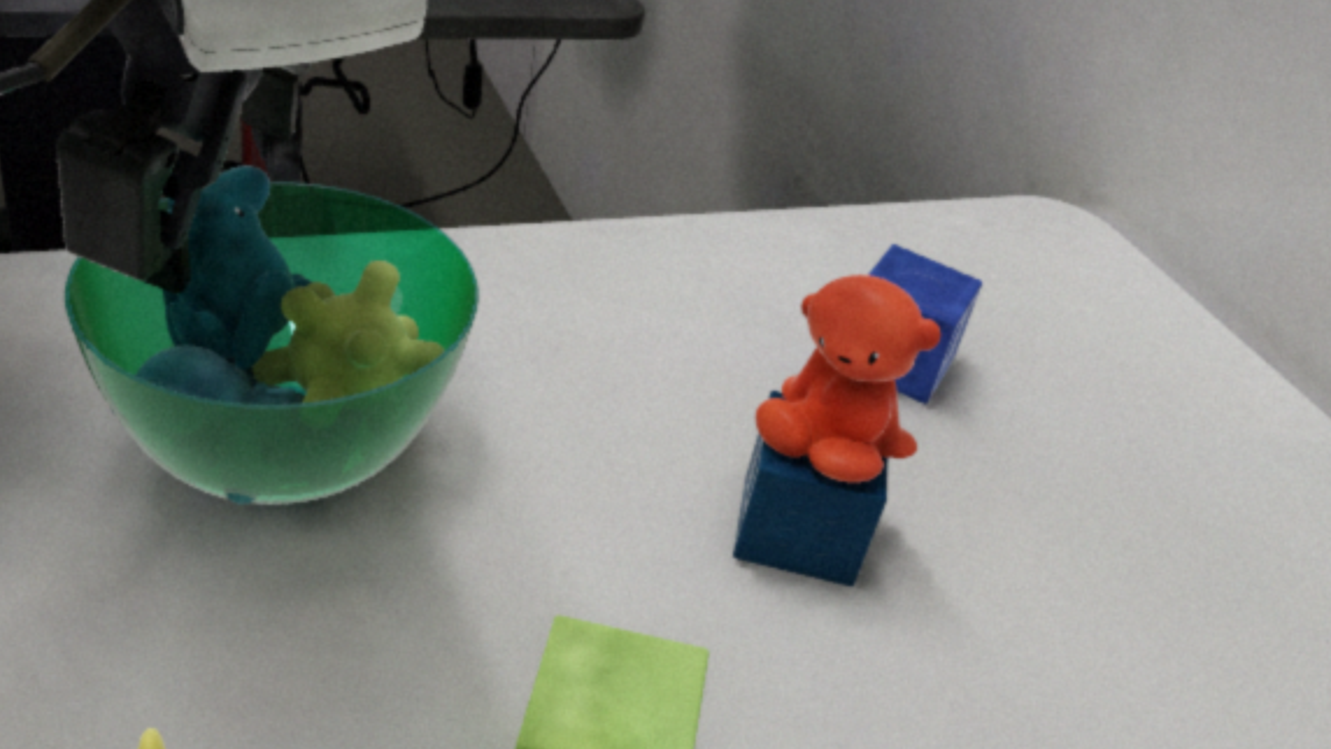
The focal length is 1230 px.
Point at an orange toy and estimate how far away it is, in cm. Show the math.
Pixel: (843, 387)
Opposite edges: (819, 471), (897, 286)
Size in pixels = sqrt((897 - 819)^2 + (471 - 286)^2) = 201 px
Physical size ≈ 8.1 cm
Depth = focal length * physical size / size in pixels = 1230 * 8.1 / 201 = 49.6 cm
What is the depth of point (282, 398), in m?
0.497
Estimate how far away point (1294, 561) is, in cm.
60.8
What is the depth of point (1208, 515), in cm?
62.3
